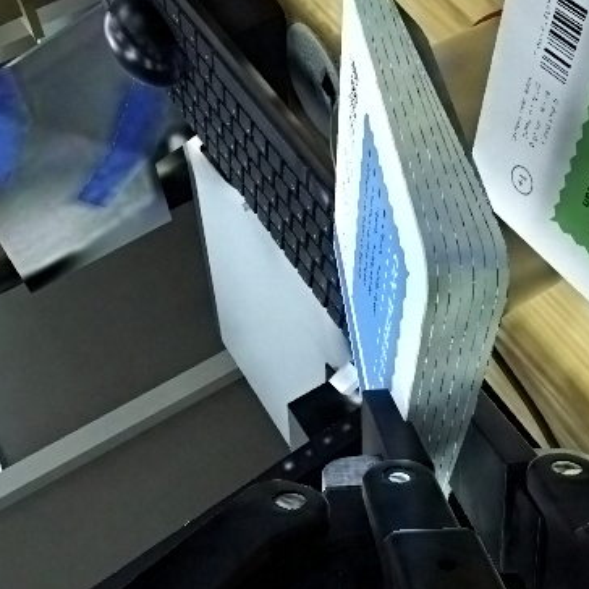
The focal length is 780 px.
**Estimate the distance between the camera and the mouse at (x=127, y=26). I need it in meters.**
0.572 meters

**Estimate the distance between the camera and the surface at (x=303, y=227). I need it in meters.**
0.516 meters

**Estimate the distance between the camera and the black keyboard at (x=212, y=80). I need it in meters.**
0.541 meters

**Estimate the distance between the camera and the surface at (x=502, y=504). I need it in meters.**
0.136 meters

